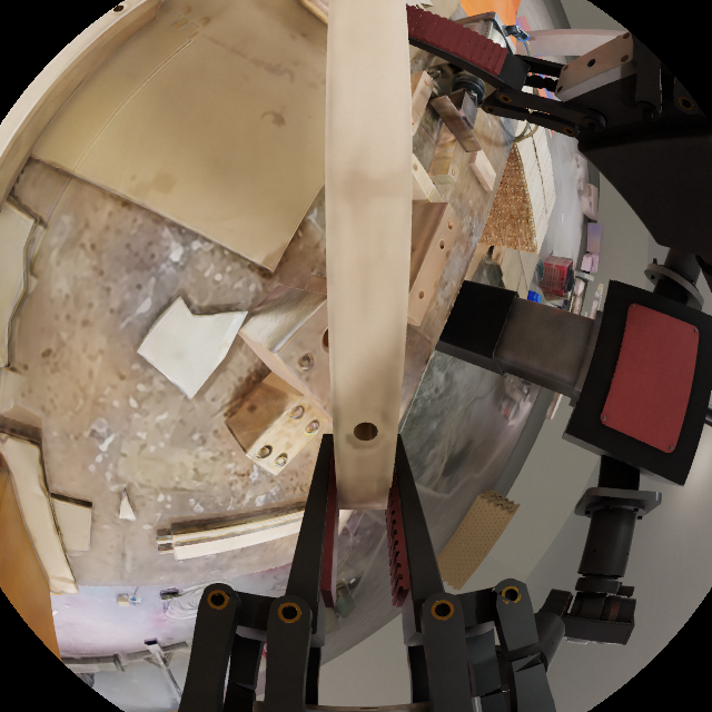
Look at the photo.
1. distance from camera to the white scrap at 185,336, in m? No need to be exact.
about 0.20 metres
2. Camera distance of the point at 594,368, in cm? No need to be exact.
about 39 centimetres
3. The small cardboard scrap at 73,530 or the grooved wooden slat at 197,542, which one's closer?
the small cardboard scrap
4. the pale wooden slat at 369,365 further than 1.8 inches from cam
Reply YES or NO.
YES
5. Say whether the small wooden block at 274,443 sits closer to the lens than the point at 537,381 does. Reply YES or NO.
YES
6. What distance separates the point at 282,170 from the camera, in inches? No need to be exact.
about 8 inches
